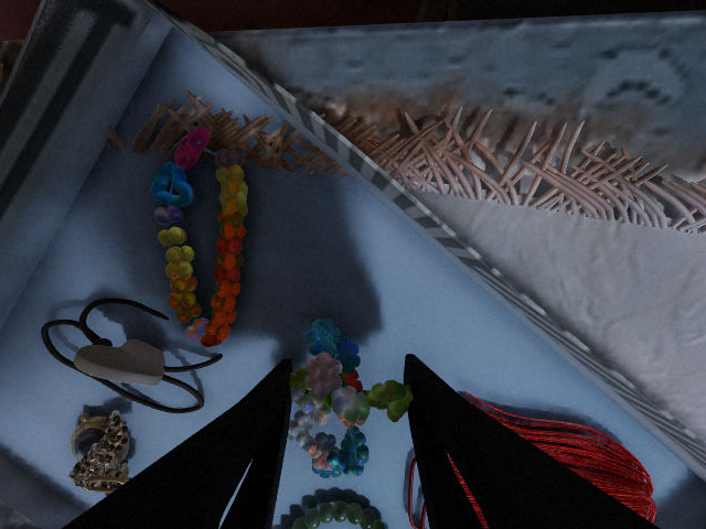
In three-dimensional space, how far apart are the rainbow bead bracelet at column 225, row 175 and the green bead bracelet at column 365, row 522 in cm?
approximately 16.9 centimetres
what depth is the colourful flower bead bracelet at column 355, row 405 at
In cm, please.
approximately 9.1 centimetres
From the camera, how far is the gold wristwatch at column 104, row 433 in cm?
approximately 13.0 centimetres
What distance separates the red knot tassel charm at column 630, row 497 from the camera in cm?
approximately 12.6 centimetres
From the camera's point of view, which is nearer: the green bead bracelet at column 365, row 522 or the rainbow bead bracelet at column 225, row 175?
the rainbow bead bracelet
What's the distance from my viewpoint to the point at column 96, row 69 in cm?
approximately 9.5 centimetres
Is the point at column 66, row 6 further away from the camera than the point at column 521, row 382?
nope
